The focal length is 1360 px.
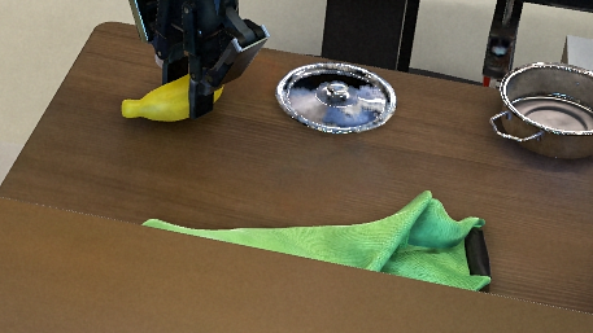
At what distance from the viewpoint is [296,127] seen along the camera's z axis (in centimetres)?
108.3

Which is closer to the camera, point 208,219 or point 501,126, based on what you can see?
point 208,219

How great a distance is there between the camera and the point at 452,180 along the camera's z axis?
104.6cm

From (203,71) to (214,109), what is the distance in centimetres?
6.3

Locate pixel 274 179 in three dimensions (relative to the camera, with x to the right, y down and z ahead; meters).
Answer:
(-0.017, 0.010, 1.028)

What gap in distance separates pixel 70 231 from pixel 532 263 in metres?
0.364

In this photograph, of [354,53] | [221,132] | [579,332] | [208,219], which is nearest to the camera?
[579,332]

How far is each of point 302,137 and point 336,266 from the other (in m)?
0.317

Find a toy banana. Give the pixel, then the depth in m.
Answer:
(160,108), 1.053 m

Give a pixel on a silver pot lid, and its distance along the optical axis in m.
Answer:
[312,100], 1.107 m

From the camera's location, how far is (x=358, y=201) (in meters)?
1.016

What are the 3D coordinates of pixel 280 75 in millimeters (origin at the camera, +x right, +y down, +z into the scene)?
(-13, -76, 1138)

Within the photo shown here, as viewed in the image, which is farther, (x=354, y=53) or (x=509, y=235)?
(x=354, y=53)

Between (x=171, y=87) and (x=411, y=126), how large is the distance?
196 millimetres

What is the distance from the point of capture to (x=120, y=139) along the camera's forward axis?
1051 millimetres

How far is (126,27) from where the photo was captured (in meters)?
1.176

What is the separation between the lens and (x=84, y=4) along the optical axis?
2508 mm

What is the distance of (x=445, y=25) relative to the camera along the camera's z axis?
2.542 m

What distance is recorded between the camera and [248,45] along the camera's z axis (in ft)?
3.245
